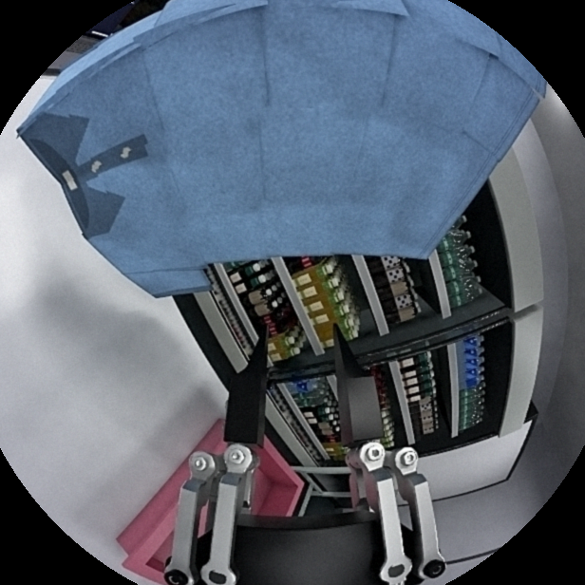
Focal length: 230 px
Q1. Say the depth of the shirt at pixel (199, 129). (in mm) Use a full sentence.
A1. Measured from the camera, the shirt at pixel (199, 129) is 127 millimetres away.

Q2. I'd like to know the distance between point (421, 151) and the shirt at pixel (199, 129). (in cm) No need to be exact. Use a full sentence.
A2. The direct distance between point (421, 151) and the shirt at pixel (199, 129) works out to 18 centimetres.

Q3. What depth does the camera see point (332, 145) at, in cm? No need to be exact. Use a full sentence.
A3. In camera coordinates, point (332, 145) has a depth of 15 centimetres.

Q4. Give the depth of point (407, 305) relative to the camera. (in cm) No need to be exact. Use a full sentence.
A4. Relative to the camera, point (407, 305) sits at a depth of 101 centimetres.

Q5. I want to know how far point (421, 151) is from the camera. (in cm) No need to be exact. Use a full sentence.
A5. The z-distance from the camera to point (421, 151) is 14 centimetres.

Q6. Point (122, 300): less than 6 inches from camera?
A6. No.

